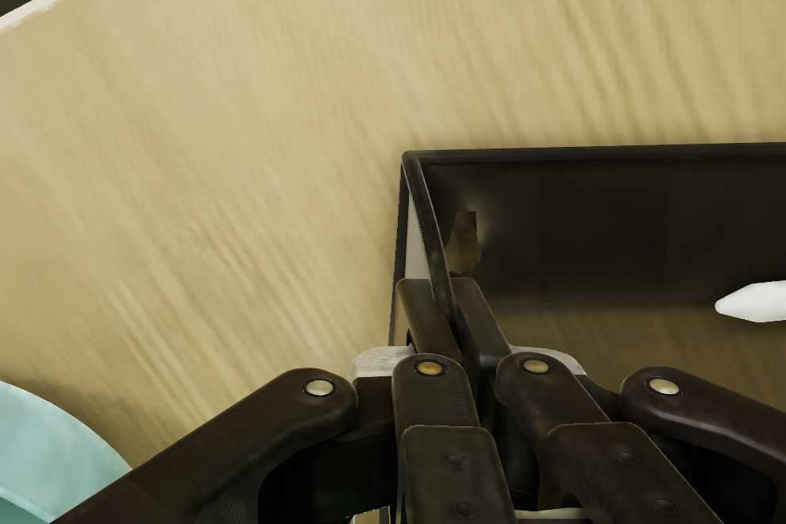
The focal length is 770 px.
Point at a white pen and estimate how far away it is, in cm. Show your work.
Pixel: (765, 300)
Endpoints: (756, 283), (760, 322)
Apparent span = sqrt((760 - 756)^2 + (322 - 283)^2) = 39 px
Real span: about 1.0 cm
Distance = focal length * real span / apparent span = 770 * 1.0 / 39 = 19.7 cm
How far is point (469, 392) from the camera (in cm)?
11.8
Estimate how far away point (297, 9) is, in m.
0.189
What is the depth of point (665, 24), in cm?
19.1
